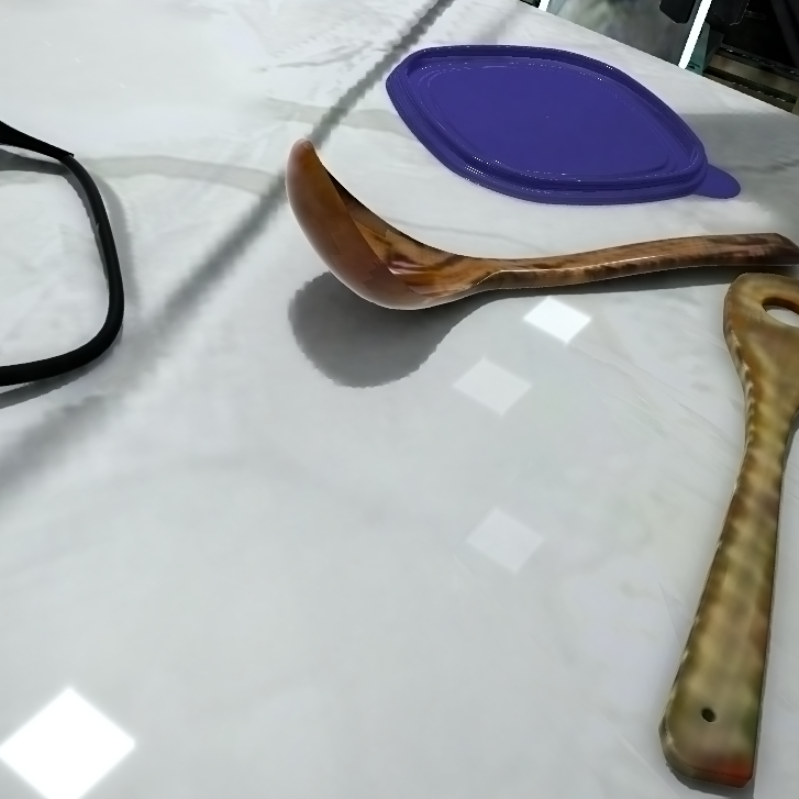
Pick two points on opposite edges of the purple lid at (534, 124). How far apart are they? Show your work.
Physical size: about 17.4 cm
Opposite edges: (400, 117), (694, 133)
Size in pixels = sqrt((694 - 400)^2 + (133 - 117)^2) = 294 px
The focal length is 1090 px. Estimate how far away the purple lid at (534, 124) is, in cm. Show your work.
Depth = focal length * physical size / size in pixels = 1090 * 17.4 / 294 = 64.5 cm
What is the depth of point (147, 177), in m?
0.51
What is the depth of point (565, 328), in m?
0.48
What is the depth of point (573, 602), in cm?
35.7
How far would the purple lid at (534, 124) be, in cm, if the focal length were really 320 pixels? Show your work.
Depth = focal length * physical size / size in pixels = 320 * 17.4 / 294 = 18.9 cm
